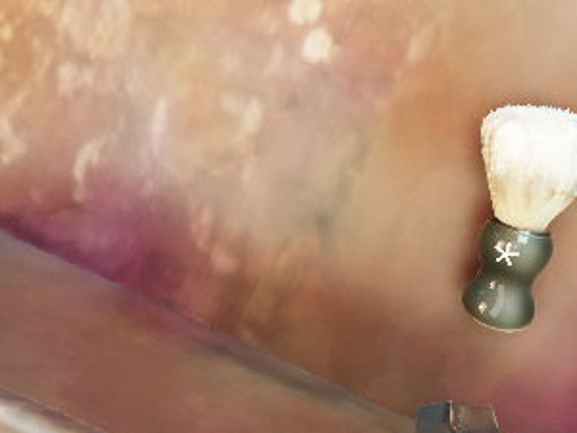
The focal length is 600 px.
what's the real distance the point at (564,0) to the point at (135,131)
Answer in a sentence.
The point at (564,0) and the point at (135,131) sit about 21.2 centimetres from each other.
Of the point at (564,0) and the point at (301,256), which lies nearer to the camera? Answer in a sentence.
Between the point at (564,0) and the point at (301,256), the lens is nearest to the point at (564,0).
How far back from the lens is the point at (249,79)? Answer in a sentence.
The distance from the camera to the point at (249,79) is 28.9 centimetres.
Which is farther from the spot the photo was taken from, the point at (445,391) or the point at (74,364)? Answer in a sentence.
Of the point at (445,391) and the point at (74,364), the one with the larger depth is the point at (445,391).
The point at (135,131): how much farther than the point at (85,428)? Answer in a sentence.
From the camera, the point at (135,131) is more distant than the point at (85,428) by 8.2 centimetres.
How far is the point at (74,364) to the point at (301,256)? Answer in a sentence.
The estimated distance from the point at (301,256) to the point at (74,364) is 10.7 centimetres.
